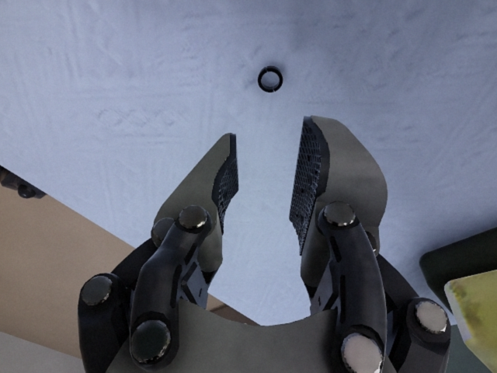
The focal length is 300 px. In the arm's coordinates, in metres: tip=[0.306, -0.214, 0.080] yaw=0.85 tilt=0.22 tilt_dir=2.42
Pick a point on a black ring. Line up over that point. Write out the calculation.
Black ring: at (263, 71)
Where the gripper would land: (270, 92)
Offset right in the image ≈ -0.004 m
Offset up in the image ≈ 0.014 m
Image right, in the arm's axes = (cos(yaw), sin(yaw)) = (cos(0.85), sin(0.85)) = (0.660, 0.751)
Image up, in the arm's axes = (-sin(yaw), cos(yaw)) = (-0.751, 0.660)
Move = offset right × image right + offset up × image up = -0.004 × (0.660, 0.751) + 0.014 × (-0.751, 0.660) = (-0.013, 0.006) m
New position = tip + move = (0.306, -0.214) + (-0.013, 0.006) = (0.293, -0.208) m
Distance to move = √((-0.013)² + 0.006²) = 0.014 m
Lined up before moving (within 0.02 m)? 0.014 < 0.02, so yes
